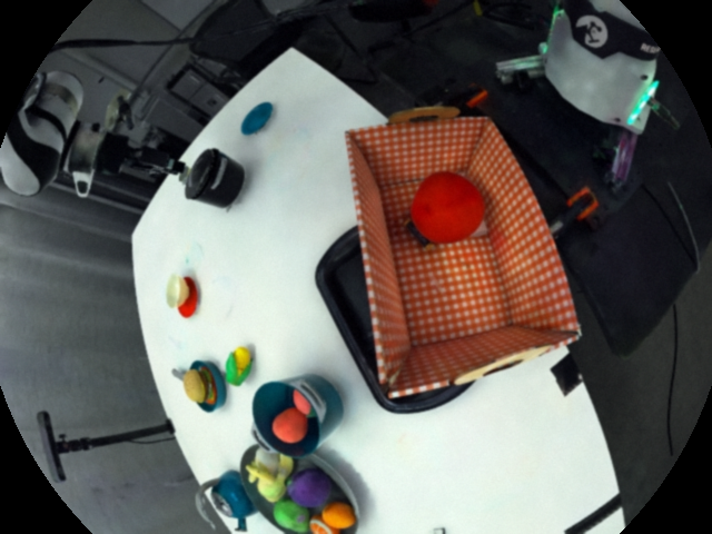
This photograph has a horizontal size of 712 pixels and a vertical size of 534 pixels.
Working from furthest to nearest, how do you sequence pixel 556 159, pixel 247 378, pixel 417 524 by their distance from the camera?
pixel 247 378 > pixel 417 524 > pixel 556 159

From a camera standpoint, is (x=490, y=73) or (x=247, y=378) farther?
(x=247, y=378)

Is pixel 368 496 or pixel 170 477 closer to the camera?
pixel 368 496

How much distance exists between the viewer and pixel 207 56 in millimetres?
1050

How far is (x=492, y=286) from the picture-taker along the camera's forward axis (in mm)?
275

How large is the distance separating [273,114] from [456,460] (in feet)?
2.446

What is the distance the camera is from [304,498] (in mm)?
276

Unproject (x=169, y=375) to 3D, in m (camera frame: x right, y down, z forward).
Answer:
(-0.505, 0.294, 0.530)

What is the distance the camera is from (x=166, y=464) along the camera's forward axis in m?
0.659

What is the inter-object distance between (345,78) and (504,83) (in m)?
1.541

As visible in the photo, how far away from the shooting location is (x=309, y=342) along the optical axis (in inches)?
15.00

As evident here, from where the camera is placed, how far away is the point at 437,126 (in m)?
0.258

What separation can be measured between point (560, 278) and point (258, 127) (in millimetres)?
626

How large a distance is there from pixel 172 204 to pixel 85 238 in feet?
3.814

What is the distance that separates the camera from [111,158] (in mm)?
258

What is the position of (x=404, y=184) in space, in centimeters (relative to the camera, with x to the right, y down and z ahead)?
(6.4, -11.0, 32.6)

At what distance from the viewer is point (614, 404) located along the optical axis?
0.624 metres
